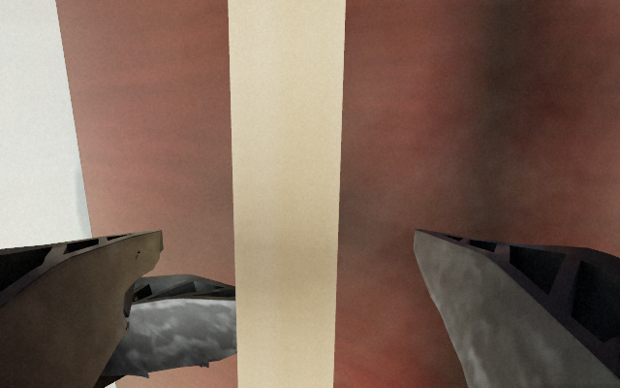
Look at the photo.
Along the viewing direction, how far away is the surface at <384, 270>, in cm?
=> Somewhere near 29.1 centimeters.
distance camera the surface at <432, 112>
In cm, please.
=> I'd estimate 25.0 centimeters.
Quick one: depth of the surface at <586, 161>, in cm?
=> Looks like 20.5 centimeters.
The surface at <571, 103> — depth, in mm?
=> It's about 205 millimeters away.
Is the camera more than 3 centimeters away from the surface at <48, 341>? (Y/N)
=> Y
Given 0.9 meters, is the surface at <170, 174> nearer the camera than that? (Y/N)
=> Y
